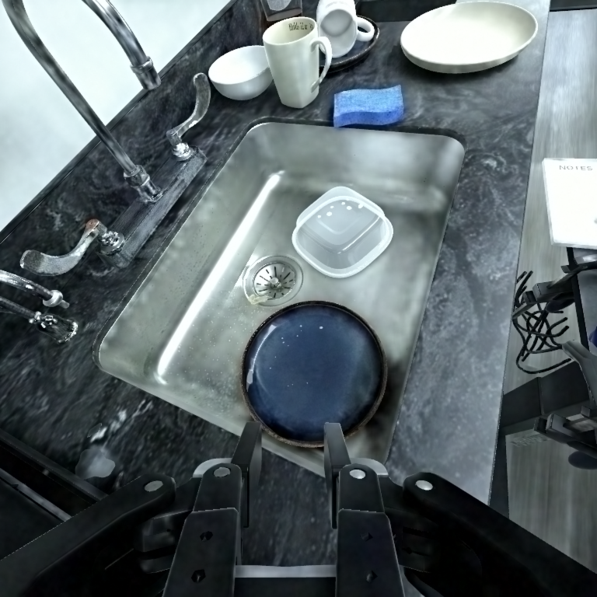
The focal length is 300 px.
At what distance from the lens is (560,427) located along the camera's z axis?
414 mm

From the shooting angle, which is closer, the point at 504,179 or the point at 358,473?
the point at 358,473

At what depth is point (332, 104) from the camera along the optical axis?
1.885 feet

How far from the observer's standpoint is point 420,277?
1.719 feet

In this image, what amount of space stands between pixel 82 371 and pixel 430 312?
438mm

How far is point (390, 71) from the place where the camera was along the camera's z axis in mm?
592

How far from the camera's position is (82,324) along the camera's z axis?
429 millimetres

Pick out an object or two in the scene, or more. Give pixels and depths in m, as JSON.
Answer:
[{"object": "faucet handle", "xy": [64, 263], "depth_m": 0.393}, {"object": "blue sponge", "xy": [371, 109], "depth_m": 0.508}, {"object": "cream mug", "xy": [294, 36], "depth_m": 0.551}, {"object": "white bowl", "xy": [251, 68], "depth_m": 0.657}, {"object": "dark blue plate", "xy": [307, 381], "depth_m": 0.463}, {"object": "clear plastic container", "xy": [361, 229], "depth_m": 0.533}]

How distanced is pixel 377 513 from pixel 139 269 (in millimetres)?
477

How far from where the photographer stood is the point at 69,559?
0.212 feet

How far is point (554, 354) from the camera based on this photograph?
3.565 ft

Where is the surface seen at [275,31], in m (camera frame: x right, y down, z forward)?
(-0.040, -0.471, 0.537)

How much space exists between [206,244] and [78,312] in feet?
0.76

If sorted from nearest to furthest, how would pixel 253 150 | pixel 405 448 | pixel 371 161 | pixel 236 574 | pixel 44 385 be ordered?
pixel 236 574 < pixel 405 448 < pixel 44 385 < pixel 371 161 < pixel 253 150

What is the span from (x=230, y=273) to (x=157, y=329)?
0.564 ft

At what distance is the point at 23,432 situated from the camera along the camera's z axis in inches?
14.41

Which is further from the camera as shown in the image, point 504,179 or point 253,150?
point 253,150

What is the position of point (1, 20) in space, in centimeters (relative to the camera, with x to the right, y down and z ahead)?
(-34.3, -32.1, 35.2)
